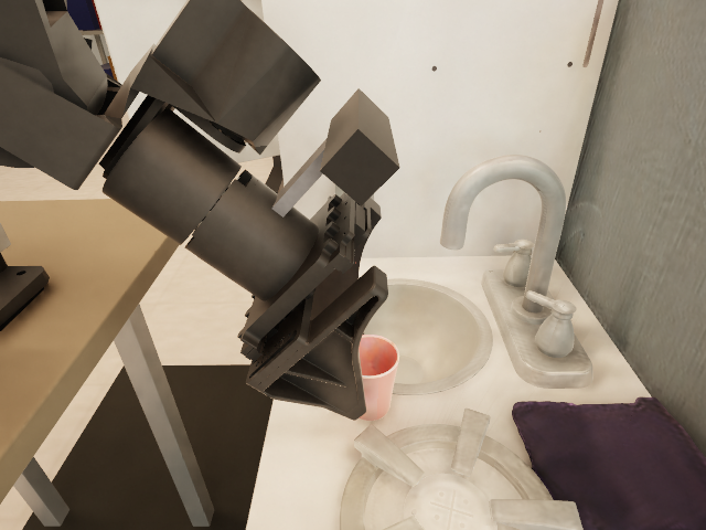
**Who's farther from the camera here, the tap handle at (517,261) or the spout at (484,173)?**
tap handle

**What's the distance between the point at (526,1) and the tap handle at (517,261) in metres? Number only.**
0.231

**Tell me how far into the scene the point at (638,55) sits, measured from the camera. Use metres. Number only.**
0.363

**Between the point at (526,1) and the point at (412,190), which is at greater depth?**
point at (412,190)

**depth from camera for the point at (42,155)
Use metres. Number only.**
0.187

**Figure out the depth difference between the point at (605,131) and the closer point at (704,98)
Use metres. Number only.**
0.121

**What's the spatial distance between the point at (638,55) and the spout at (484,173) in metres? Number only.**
0.171

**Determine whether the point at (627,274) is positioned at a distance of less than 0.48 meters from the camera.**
yes

